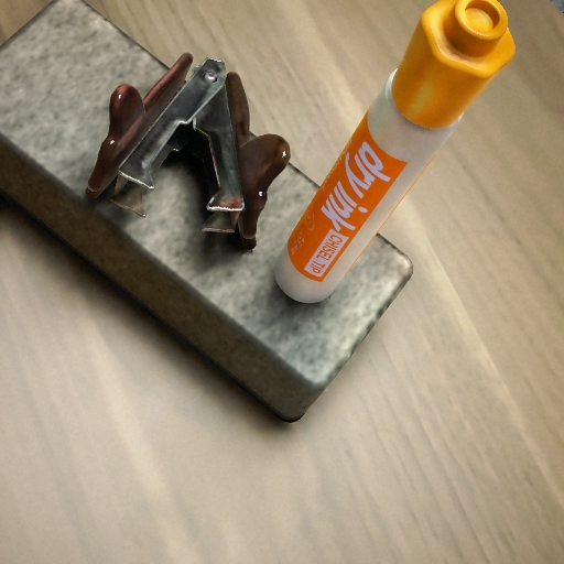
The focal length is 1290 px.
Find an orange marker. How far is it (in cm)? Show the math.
Location: (350, 201)
Endpoints: (328, 173), (390, 214)
Span in the image = √((390 - 328)² + (214 - 173)²) = 74 px
True span ≈ 1.7 cm
Distance from the camera = focal length · true span / span in the image = 1290 · 1.7 / 74 = 29.6 cm
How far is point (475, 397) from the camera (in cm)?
37.6
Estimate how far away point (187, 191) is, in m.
0.345
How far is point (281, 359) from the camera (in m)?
0.333
